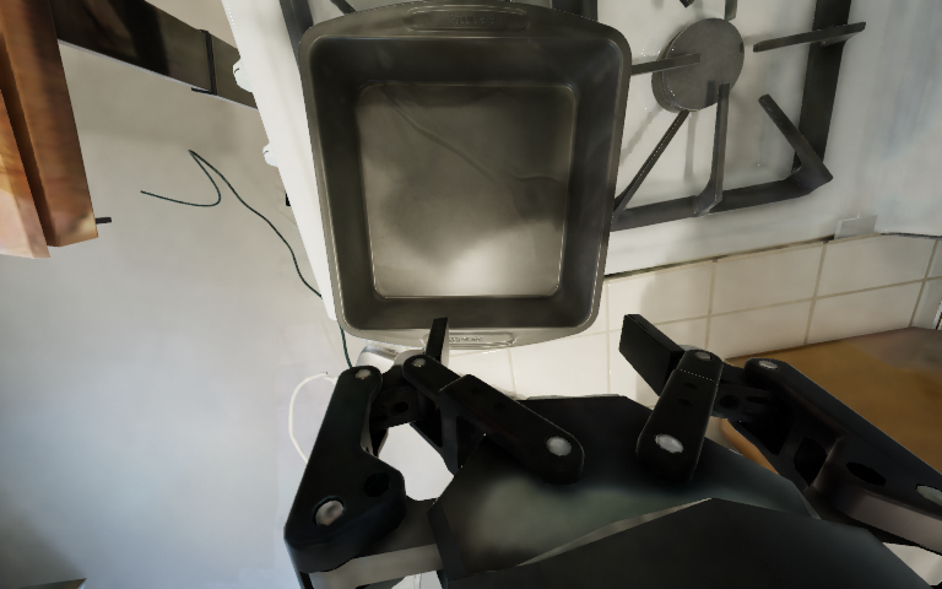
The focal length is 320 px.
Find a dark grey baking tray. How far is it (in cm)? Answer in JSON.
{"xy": [482, 178], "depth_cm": 27.3}
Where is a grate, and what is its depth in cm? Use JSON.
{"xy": [829, 26], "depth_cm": 27.0}
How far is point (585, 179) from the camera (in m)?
0.256
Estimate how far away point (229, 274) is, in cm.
126.7
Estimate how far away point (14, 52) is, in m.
0.349
